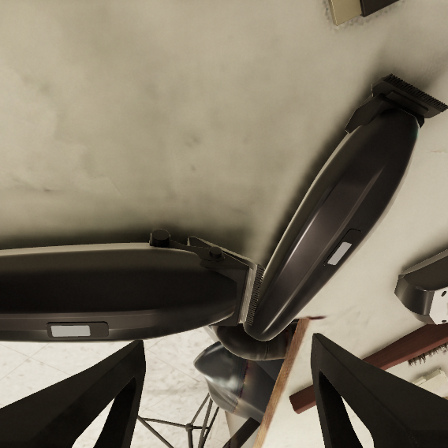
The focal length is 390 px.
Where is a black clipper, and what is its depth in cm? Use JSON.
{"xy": [17, 295], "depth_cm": 16.8}
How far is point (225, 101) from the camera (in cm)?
17.5
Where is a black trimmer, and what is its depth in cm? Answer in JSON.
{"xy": [379, 140], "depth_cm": 17.6}
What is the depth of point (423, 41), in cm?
17.9
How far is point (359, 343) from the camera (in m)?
0.319
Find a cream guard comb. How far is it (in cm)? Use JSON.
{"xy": [433, 383], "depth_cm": 38.4}
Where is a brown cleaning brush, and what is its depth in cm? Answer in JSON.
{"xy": [409, 352], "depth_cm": 31.5}
